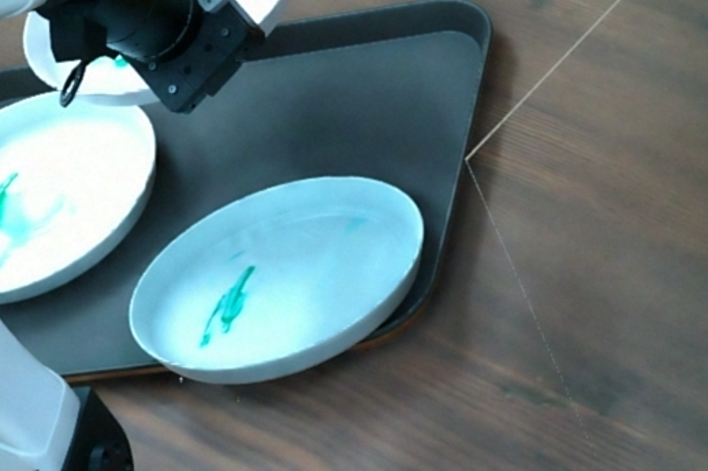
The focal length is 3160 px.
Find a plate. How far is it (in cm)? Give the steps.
Position in the image: (220, 283)
Edge pixels: (139, 343), (422, 218)
Apparent size = √((422 − 139)² + (343 − 218)²) = 309 px
Actual size ≈ 18.4 cm
Depth = focal length × actual size ÷ apparent size = 3160 × 18.4 ÷ 309 = 188.2 cm
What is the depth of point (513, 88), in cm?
196.6
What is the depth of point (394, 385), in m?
1.82
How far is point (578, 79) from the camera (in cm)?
194.6
